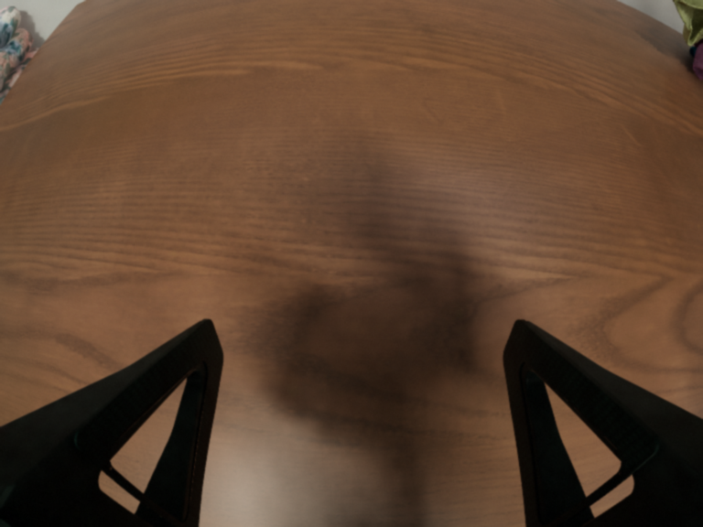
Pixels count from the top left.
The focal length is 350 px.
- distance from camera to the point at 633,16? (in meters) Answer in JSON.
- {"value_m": 0.349}
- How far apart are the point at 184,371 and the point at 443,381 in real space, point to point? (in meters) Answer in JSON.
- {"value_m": 0.140}
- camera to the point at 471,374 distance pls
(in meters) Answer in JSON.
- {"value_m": 0.177}
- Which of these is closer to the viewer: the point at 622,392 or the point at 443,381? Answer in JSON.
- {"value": "point at 622,392"}
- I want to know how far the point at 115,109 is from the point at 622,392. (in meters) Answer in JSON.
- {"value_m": 0.383}
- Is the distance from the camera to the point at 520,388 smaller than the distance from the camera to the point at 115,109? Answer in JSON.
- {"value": true}
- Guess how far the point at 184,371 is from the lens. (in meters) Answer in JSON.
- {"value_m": 0.077}
